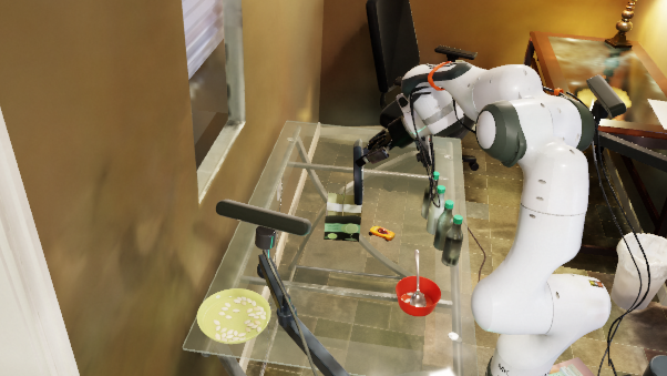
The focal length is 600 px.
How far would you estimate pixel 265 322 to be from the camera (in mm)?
1523

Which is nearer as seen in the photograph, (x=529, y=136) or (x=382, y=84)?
(x=529, y=136)

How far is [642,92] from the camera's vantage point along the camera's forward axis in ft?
9.493

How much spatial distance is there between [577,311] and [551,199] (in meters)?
0.221

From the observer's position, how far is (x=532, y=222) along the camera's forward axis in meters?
1.042

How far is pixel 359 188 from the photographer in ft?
5.527

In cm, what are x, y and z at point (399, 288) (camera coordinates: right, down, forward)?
(17.8, 27.2, 161.3)

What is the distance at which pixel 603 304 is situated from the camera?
108.3cm

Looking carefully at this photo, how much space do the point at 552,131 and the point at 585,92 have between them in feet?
6.601

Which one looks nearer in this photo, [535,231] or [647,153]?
[535,231]

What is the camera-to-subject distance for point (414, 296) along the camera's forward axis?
1.609 m

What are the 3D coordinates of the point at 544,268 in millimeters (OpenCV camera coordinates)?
(367, 141, 1042)

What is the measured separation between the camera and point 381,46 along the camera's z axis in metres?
3.129

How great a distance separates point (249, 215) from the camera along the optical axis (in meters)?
1.061

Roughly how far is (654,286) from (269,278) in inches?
85.57

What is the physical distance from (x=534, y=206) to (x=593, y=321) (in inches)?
9.69

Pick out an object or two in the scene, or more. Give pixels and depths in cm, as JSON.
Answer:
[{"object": "yellow dish", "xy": [215, 301], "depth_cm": 157.3}, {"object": "black remote control", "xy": [357, 172], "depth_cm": 166.1}, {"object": "red bowl", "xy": [435, 293], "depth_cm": 160.5}, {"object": "bottle", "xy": [457, 239], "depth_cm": 168.6}]

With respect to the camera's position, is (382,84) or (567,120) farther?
(382,84)
